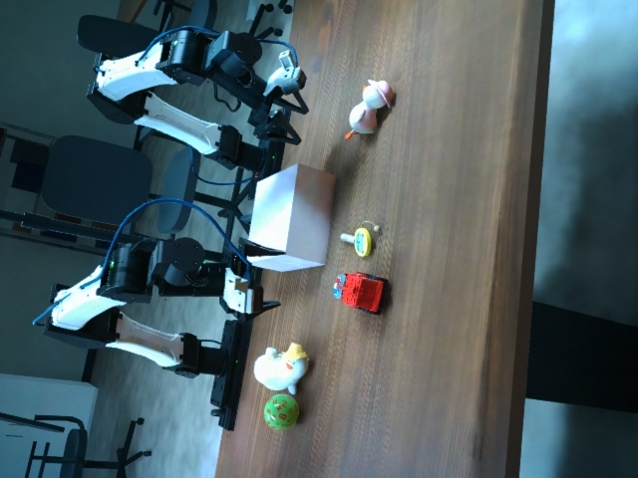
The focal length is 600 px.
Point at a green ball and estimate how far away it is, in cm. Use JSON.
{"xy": [286, 412], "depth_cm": 110.7}
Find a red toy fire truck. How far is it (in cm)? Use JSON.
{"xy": [354, 292], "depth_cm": 95.4}
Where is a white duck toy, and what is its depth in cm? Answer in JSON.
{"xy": [266, 371], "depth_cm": 115.1}
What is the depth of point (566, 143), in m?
1.669
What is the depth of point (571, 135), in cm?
166.1
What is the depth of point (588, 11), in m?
1.708
